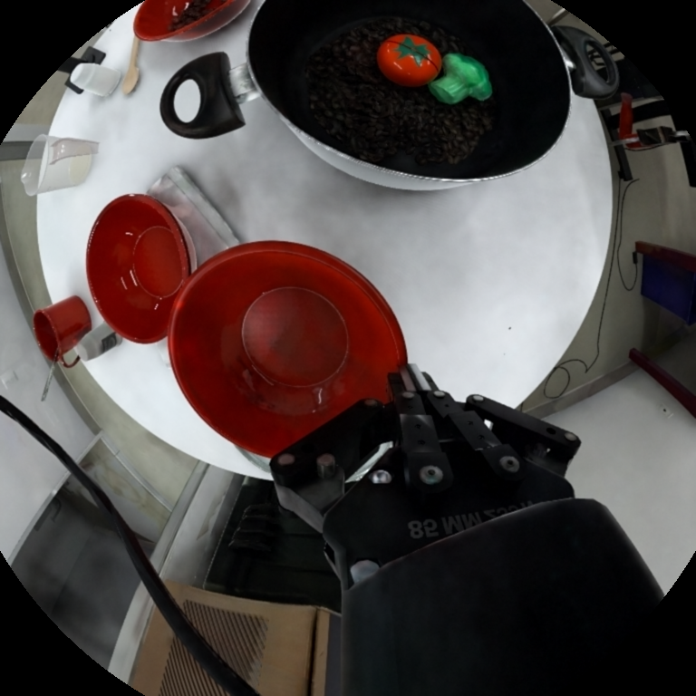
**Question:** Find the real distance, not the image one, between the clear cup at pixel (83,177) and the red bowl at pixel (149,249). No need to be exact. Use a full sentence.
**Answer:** Going straight from the clear cup at pixel (83,177) to the red bowl at pixel (149,249) covers 19 centimetres.

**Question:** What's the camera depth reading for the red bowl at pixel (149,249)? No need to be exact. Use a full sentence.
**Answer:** From the look of it, the red bowl at pixel (149,249) is 25 centimetres from the camera.

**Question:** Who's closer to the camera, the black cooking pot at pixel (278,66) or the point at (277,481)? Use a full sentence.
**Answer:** Out of the black cooking pot at pixel (278,66) and the point at (277,481), closest to the camera is the point at (277,481).

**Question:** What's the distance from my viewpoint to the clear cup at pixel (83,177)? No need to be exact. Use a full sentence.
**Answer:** The camera sees the clear cup at pixel (83,177) at a depth of 20 centimetres.

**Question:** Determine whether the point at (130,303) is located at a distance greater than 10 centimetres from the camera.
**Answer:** Yes

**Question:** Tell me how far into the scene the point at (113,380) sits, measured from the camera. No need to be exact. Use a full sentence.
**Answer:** The point at (113,380) is at a depth of 36 centimetres.

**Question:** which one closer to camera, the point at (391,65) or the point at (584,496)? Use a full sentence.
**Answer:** Depth-wise, of the point at (391,65) and the point at (584,496), the nearer is the point at (391,65).

